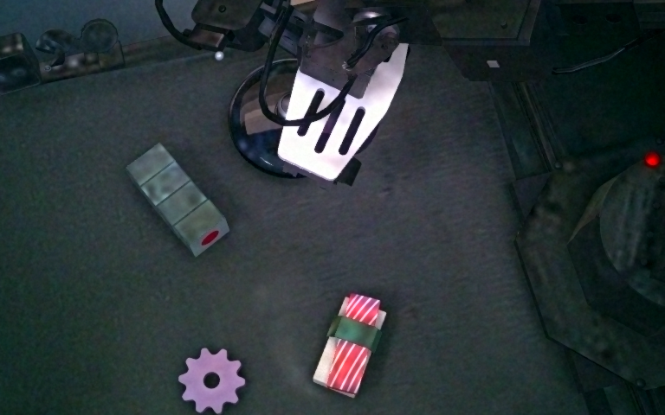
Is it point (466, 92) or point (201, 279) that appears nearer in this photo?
point (201, 279)

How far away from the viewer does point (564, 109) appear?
0.795m

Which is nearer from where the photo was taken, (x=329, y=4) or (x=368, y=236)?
(x=329, y=4)

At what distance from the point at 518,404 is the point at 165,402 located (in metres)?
0.287

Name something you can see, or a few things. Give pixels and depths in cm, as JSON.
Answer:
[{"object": "grey-green block", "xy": [150, 169], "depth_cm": 73.0}, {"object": "purple gear", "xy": [222, 390], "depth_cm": 69.9}]

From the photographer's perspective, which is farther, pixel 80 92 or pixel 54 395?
pixel 80 92

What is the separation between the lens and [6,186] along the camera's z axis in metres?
0.764

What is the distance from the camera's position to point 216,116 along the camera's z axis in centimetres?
78.7

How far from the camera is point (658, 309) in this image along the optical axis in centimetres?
63.9

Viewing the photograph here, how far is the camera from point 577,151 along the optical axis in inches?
30.76

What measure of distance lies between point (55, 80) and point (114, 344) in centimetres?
25.4

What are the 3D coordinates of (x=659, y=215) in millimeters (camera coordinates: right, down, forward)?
(246, 6, 651)

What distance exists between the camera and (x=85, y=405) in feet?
2.309

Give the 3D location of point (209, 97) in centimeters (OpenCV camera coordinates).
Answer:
(-11.3, -10.1, 79.3)

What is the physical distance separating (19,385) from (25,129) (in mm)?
229

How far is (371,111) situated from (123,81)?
313mm

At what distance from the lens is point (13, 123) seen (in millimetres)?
783

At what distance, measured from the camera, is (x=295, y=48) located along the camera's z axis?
0.562 meters
